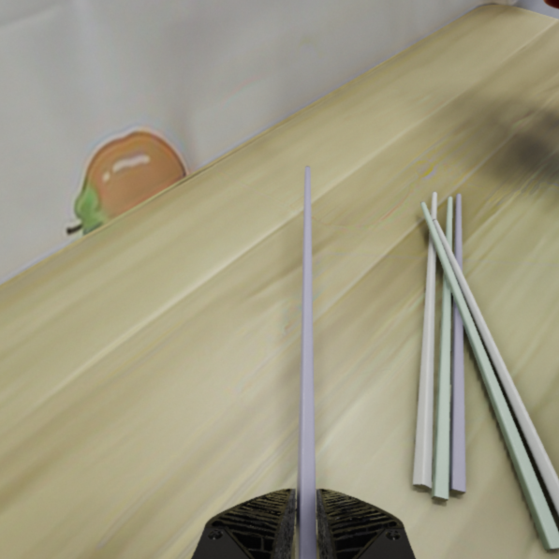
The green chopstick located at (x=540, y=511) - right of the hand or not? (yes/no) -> Yes.
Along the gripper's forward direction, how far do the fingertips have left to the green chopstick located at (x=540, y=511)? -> Roughly 1.0 in.
